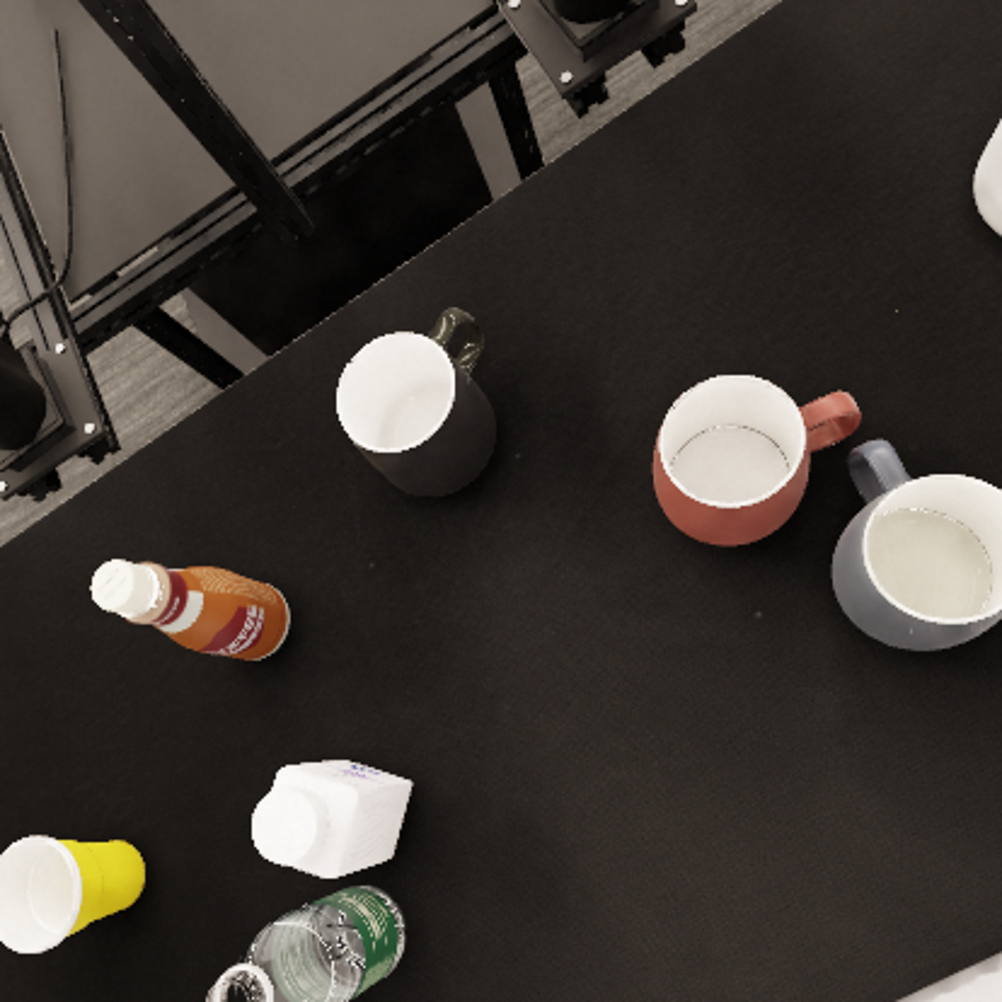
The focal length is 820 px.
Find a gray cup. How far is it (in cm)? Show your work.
Pixel: (923, 569)
Endpoints: (887, 643), (956, 474)
Size in pixels = √((956 - 887)² + (643 - 474)²) = 183 px
Physical size ≈ 9.9 cm
Depth = focal length × physical size / size in pixels = 820 × 9.9 / 183 = 44.4 cm
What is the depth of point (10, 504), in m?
1.698
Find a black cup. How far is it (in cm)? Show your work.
Pixel: (448, 417)
Endpoints: (393, 334), (458, 490)
Size in pixels = √((458 - 393)² + (490 - 334)²) = 169 px
Physical size ≈ 11.5 cm
Depth = focal length × physical size / size in pixels = 820 × 11.5 / 169 = 55.8 cm
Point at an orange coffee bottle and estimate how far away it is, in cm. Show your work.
Pixel: (187, 618)
Endpoints: (177, 643), (203, 566)
Size in pixels = √((203 - 177)² + (643 - 566)²) = 81 px
Physical size ≈ 5.3 cm
Depth = focal length × physical size / size in pixels = 820 × 5.3 / 81 = 53.7 cm
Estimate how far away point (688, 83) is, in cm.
60.6
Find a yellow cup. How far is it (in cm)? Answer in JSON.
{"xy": [49, 891], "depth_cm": 58.9}
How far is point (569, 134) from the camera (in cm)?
148.0
